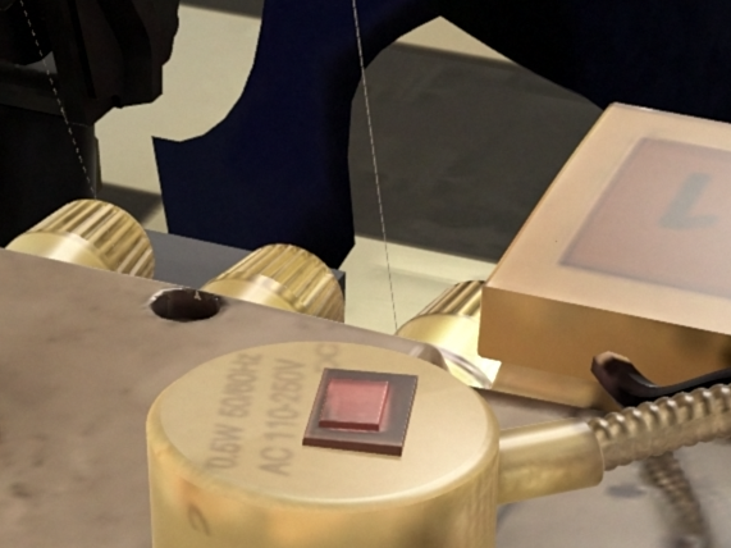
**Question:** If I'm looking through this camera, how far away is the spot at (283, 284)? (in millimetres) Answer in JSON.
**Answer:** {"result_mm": 469}

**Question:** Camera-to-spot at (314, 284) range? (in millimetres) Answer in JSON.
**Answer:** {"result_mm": 474}

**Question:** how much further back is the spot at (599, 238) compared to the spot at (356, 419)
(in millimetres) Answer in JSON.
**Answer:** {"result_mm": 81}

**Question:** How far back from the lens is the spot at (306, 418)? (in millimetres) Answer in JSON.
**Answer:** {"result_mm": 338}

